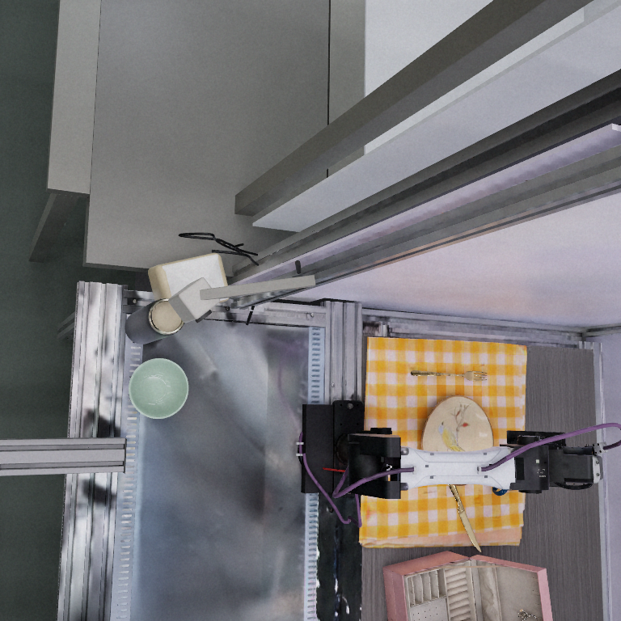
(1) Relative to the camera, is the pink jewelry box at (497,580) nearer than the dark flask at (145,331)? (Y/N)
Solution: N.
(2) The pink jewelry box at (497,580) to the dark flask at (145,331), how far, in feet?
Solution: 3.0
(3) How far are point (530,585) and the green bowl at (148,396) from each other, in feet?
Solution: 2.8
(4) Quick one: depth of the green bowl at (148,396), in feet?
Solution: 4.3
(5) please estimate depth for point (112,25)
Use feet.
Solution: 4.4
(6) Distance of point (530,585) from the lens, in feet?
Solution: 4.6
